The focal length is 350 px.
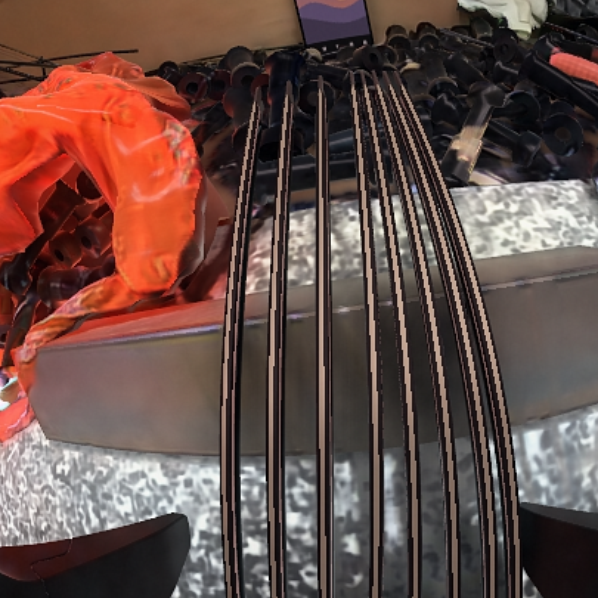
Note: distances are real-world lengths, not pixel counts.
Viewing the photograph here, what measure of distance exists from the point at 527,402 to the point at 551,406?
1.0cm

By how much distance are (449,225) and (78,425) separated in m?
0.17

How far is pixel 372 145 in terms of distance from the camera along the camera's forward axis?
102mm

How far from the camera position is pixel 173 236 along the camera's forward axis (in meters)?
0.12

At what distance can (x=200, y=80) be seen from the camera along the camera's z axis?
0.735ft

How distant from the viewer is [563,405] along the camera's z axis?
9.0 cm

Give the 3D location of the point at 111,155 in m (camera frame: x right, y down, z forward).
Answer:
(-0.071, -0.053, 0.111)

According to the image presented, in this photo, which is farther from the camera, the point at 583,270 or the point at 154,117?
the point at 154,117

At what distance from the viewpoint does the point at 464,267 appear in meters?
0.08

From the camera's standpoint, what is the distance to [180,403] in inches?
4.50

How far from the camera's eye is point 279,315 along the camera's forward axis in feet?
0.30

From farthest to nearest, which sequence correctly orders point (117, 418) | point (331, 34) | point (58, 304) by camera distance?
point (331, 34) > point (58, 304) > point (117, 418)

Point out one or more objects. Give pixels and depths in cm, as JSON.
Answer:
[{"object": "rod", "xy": [378, 459], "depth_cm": 7.4}]

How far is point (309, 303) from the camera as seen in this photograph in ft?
0.36

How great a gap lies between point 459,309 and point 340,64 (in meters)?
0.26

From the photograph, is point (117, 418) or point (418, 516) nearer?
point (418, 516)

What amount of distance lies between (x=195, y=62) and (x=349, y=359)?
1.329 feet

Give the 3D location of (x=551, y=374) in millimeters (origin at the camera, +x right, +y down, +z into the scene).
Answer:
(79, 24, 88)
